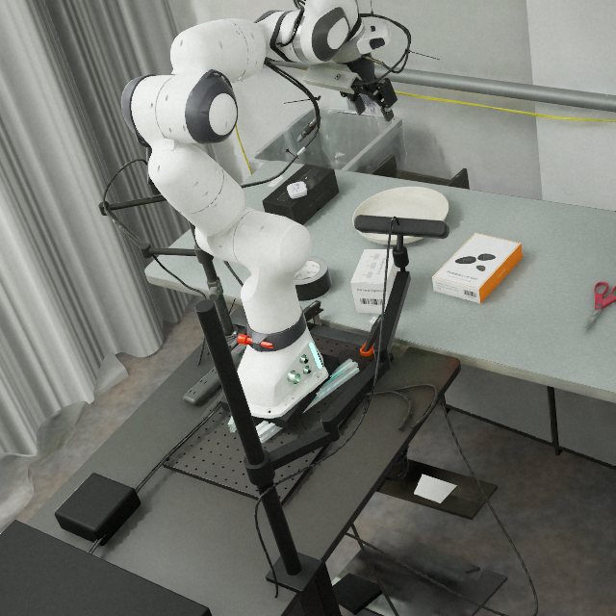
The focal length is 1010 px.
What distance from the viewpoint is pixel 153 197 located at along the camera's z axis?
2461 mm

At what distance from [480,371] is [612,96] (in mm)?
832

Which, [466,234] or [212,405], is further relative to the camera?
[466,234]

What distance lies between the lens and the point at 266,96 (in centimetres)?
348.5

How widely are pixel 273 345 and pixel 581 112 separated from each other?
1206mm

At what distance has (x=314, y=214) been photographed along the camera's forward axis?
2.737 m

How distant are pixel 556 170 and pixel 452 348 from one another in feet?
3.038

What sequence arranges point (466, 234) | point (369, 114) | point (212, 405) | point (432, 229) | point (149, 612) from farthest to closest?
1. point (369, 114)
2. point (466, 234)
3. point (212, 405)
4. point (432, 229)
5. point (149, 612)

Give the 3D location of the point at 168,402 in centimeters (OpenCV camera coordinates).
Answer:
(-30.6, 20.9, 221.9)

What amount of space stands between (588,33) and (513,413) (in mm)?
1059

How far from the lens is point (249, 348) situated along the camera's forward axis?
2.062 meters

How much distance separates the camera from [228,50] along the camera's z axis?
5.636ft

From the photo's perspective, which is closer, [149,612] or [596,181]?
[149,612]

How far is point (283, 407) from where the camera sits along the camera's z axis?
2.033 meters

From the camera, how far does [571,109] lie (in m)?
2.712

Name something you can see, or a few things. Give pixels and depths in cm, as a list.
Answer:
- red handled scissors (603,303): 217.7 cm

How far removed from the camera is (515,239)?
245.3 centimetres

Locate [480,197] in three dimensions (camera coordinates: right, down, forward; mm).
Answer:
(451, -288, 2633)
